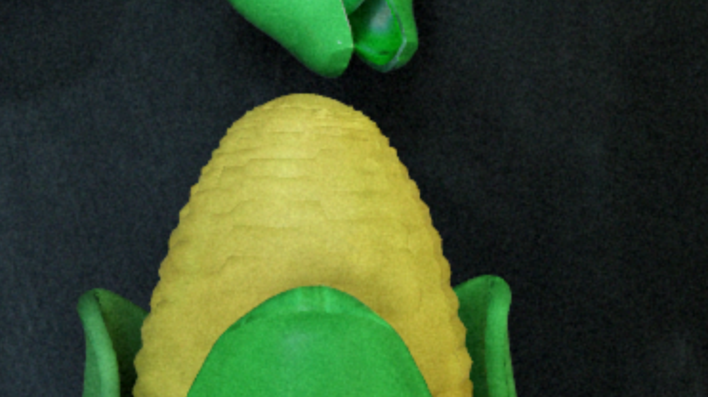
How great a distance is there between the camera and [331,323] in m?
0.111

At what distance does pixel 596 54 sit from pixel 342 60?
0.058 metres

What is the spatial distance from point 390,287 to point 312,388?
0.051 ft

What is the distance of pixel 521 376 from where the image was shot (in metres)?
0.216

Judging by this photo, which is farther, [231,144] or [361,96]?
[361,96]

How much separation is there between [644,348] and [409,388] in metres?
0.113

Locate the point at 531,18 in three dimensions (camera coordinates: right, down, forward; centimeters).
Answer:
(3.2, -3.3, 21.1)

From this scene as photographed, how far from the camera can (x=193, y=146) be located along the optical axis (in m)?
0.206

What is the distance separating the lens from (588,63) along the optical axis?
213mm

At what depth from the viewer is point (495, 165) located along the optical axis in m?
0.212

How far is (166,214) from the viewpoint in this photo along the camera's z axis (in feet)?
0.678

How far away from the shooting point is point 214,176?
0.415 ft

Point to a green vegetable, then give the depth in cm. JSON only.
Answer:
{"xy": [302, 8], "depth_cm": 17.8}

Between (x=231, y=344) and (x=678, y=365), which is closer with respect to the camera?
(x=231, y=344)

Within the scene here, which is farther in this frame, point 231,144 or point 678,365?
point 678,365

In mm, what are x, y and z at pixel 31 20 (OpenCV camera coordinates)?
(-58, -32, 202)

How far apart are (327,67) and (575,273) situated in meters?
0.068

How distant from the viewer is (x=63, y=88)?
8.00 inches
